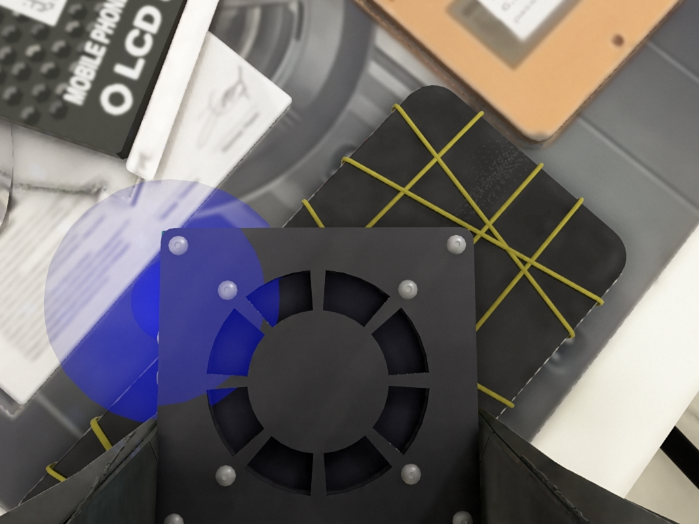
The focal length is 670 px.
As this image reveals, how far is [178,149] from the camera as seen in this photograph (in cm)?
18.7

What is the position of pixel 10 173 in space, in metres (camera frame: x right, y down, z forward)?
(-0.094, -0.024, 0.183)

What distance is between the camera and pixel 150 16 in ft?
0.591

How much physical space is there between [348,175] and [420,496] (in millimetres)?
85

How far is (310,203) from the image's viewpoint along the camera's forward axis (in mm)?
178

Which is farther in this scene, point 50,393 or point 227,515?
point 50,393

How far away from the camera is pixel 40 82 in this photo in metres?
0.167

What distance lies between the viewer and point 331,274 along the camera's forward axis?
0.139 metres

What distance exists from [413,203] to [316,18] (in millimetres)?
64

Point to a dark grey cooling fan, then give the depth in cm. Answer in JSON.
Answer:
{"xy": [257, 429], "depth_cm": 13.5}

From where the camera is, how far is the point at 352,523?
13.0 cm

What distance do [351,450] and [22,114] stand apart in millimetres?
115

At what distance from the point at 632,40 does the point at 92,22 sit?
149 millimetres

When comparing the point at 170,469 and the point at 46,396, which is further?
the point at 46,396

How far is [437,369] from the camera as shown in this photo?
0.134 m

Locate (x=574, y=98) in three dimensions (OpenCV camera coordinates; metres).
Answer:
(0.063, -0.046, 0.191)

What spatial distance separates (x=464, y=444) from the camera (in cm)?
13.2
